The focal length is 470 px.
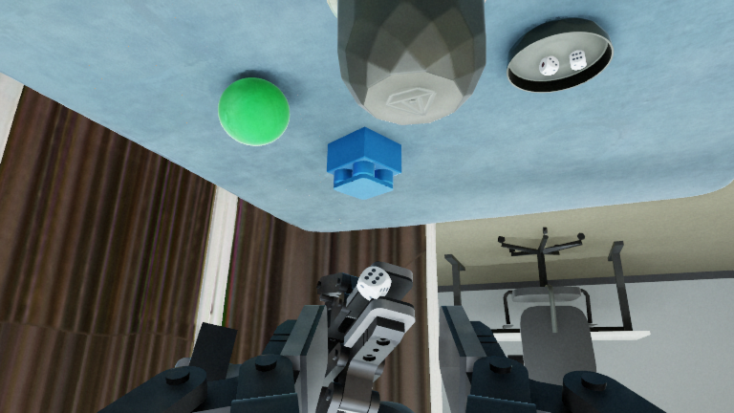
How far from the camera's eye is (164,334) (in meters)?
0.927

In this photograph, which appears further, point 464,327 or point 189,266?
point 189,266

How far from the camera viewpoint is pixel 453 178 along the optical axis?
664mm

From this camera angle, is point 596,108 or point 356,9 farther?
point 596,108

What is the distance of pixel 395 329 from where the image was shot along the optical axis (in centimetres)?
21.0

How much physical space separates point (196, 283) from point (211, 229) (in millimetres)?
125

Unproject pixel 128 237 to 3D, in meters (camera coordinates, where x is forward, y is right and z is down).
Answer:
(0.847, -0.432, 0.056)

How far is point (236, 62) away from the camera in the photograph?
0.415 m

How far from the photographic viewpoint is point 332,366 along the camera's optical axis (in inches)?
9.23

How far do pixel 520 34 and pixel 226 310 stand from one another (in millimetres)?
826

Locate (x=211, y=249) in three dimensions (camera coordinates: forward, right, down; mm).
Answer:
(1044, -347, 95)

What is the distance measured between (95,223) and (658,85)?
82.5 cm

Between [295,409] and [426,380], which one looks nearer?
[295,409]

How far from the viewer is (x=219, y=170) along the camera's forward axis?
64.9 cm

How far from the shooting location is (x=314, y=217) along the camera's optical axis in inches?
33.50

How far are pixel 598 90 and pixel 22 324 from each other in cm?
80.3

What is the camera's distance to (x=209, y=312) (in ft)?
3.262
